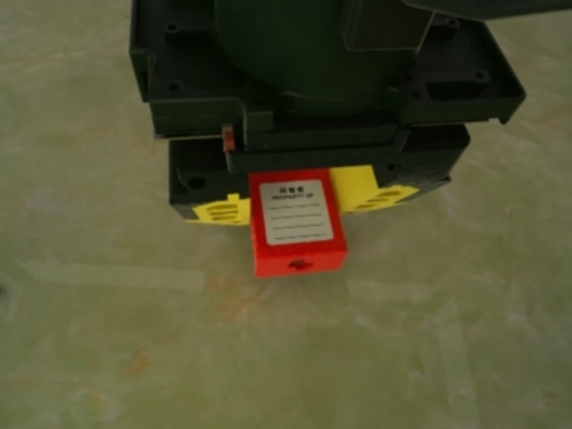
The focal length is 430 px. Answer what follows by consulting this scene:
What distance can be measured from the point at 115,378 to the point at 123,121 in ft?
0.502

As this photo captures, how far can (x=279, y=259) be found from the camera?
0.570 ft

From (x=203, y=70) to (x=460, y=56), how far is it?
7.4 cm

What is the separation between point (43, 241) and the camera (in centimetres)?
22.0

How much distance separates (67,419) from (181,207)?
0.367ft

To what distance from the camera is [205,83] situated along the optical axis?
0.363 feet

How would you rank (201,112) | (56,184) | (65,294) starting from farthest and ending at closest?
(56,184) > (65,294) > (201,112)

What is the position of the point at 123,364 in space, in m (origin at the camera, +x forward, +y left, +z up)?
(0.193, 0.073, -0.067)

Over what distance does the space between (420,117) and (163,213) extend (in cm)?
16.1

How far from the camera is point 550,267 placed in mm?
237

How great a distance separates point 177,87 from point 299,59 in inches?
1.22

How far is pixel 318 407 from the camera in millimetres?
190

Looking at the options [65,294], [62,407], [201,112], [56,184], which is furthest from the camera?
[56,184]

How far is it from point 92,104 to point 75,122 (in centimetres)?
1.7

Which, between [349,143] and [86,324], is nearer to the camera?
[349,143]

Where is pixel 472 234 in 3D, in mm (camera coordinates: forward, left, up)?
(244, -105, -11)

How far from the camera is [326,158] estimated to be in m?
0.118

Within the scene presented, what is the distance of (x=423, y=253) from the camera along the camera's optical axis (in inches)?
9.25

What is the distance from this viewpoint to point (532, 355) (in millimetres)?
210

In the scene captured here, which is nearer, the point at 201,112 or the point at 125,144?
the point at 201,112

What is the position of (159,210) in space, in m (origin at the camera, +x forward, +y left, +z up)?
(0.235, 0.069, 0.002)

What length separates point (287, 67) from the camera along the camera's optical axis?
3.94 inches

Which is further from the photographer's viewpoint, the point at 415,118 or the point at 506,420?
the point at 506,420
